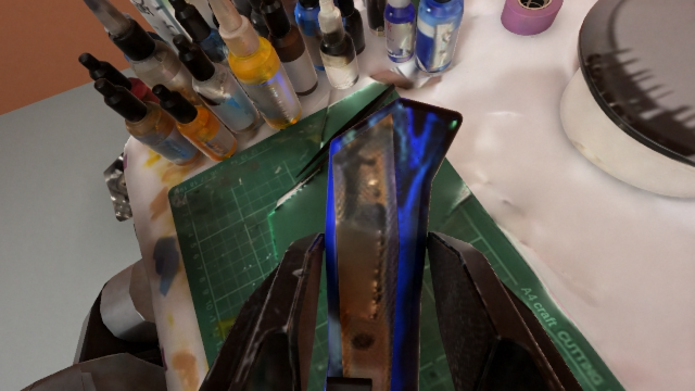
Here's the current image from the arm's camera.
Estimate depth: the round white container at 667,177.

17.7 cm

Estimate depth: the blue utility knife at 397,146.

9.5 cm

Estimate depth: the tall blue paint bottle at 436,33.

22.4 cm

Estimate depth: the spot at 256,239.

23.0 cm

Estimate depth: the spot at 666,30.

18.1 cm

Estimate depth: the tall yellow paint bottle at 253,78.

21.1 cm

